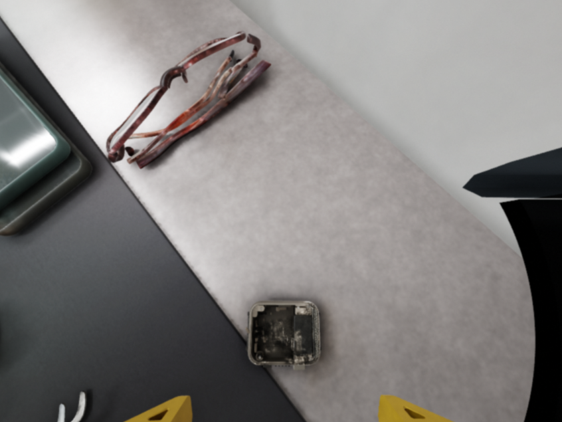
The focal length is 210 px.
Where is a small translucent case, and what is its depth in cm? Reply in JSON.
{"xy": [297, 345], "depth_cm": 12.7}
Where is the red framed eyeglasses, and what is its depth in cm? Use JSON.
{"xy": [133, 119], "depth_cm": 14.5}
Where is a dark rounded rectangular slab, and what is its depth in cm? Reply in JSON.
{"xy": [74, 165], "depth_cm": 15.2}
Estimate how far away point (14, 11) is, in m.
0.201
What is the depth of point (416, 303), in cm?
14.0
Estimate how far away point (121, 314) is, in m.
0.138
